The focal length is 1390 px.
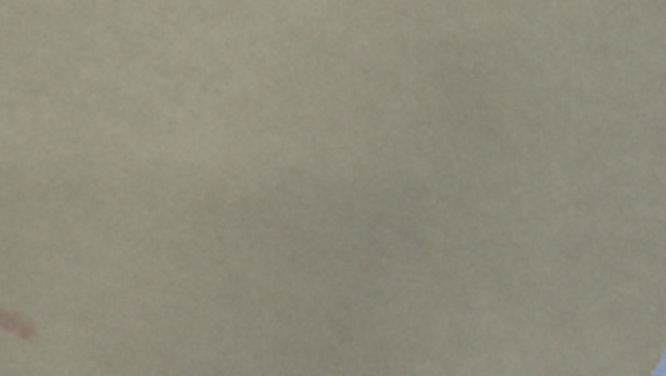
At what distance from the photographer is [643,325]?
14.5 cm

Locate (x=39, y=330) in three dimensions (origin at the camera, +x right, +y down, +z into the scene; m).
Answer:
(-0.028, 0.014, 0.132)

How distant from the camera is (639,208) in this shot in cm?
14.7

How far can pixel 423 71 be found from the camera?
14.7cm

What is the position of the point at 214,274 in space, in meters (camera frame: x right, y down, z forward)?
(-0.012, 0.009, 0.137)

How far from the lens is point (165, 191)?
139 millimetres

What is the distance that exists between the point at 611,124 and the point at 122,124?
51 mm

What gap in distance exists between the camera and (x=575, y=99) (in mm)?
149

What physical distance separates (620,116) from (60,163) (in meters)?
0.06

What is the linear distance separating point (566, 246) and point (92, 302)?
49mm

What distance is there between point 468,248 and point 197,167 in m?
0.03

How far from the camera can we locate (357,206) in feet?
0.47

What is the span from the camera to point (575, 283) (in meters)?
0.14

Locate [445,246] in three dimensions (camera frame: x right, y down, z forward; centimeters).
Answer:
(1.1, 0.6, 14.3)

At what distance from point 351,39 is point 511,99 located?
1.8 cm

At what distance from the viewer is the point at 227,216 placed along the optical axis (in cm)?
13.9

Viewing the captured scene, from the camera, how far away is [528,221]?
145mm
